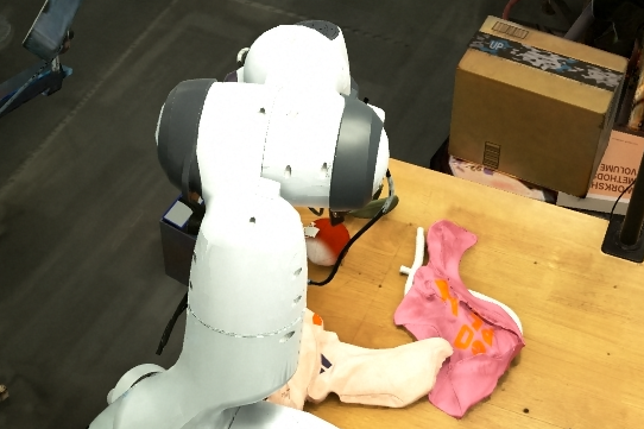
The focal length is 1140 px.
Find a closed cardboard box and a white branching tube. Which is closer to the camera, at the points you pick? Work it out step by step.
Closed cardboard box: pixel (511, 121), depth ≈ 246.4 cm
White branching tube: pixel (421, 235), depth ≈ 193.6 cm
Compare the depths: 193.6 < 246.4
Closer: white branching tube
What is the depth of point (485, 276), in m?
1.905
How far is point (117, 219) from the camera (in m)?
3.124
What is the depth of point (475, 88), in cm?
244.4
